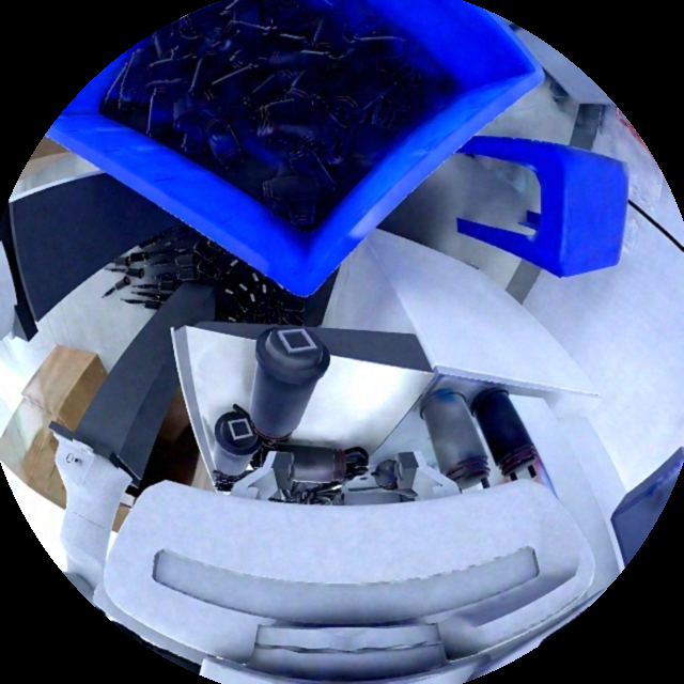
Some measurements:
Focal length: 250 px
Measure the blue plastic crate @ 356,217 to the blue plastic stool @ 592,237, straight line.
Approx. 54.6 cm.
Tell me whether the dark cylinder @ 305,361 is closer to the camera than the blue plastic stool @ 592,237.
Yes.
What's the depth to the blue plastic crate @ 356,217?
Approx. 25.2 cm.
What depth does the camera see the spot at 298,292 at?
Approx. 27.7 cm.
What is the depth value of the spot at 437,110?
Approx. 26.4 cm.
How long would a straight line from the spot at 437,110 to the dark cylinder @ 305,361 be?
Approx. 45.1 cm.
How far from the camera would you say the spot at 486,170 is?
Approx. 63.1 cm.
